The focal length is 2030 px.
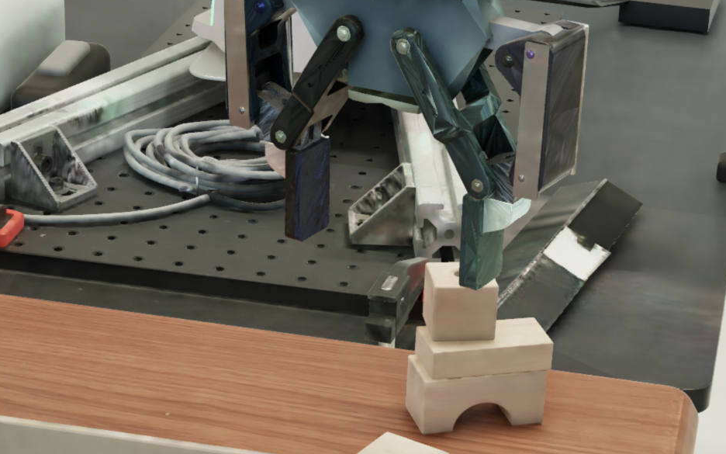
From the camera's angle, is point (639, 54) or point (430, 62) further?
point (639, 54)

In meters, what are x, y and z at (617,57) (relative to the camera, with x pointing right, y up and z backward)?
(0.208, 0.139, -1.661)

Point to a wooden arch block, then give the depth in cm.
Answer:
(519, 396), 97.3 cm

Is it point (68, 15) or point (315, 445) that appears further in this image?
point (68, 15)

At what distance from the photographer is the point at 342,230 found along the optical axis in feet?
4.189

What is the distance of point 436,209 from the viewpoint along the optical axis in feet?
4.036

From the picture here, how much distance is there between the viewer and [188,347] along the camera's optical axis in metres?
1.044

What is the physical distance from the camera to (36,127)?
1313 mm

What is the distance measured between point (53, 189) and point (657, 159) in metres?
0.435

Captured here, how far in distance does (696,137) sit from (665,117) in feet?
0.147

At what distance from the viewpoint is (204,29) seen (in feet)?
4.783

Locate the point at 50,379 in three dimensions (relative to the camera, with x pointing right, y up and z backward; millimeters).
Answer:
(-155, -76, -1005)

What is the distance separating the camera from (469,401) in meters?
0.967

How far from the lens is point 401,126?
4.486ft

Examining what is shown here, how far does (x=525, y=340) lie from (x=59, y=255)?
1.209 feet

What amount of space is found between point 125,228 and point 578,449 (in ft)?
1.342

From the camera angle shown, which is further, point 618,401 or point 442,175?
point 442,175

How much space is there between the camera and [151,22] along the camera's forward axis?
170.0 cm

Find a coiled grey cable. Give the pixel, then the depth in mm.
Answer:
(191, 142), 1376 mm
